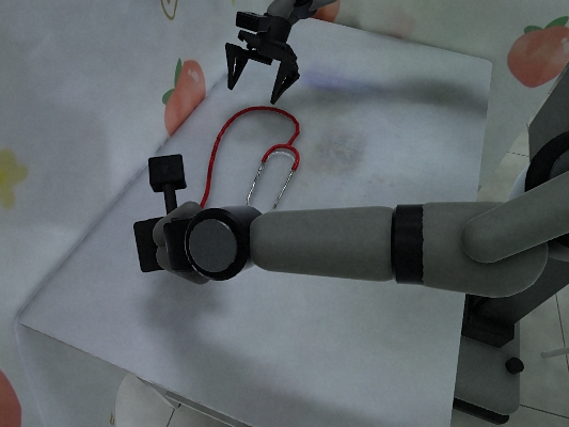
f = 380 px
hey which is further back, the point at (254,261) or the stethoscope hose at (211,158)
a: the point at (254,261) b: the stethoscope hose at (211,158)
b

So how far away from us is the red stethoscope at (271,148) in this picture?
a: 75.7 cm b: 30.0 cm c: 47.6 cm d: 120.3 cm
a

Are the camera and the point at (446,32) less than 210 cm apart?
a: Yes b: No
a

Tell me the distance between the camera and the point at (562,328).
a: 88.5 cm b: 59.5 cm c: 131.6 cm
c

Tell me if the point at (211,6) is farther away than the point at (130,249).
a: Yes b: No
a

